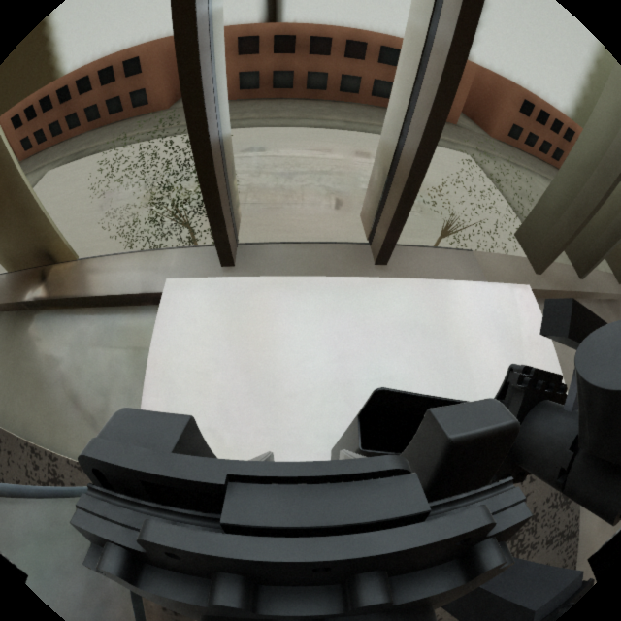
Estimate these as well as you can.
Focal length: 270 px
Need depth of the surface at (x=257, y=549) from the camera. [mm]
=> 23 millimeters.
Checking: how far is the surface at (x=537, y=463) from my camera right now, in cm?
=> 11.8 centimeters.
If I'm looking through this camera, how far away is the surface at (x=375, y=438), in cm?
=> 25.7 centimeters.
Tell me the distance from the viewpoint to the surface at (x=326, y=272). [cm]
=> 129.4 centimeters.
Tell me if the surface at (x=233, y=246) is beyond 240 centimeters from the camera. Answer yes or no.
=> No.
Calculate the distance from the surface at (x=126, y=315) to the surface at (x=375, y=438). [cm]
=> 141.8 centimeters.
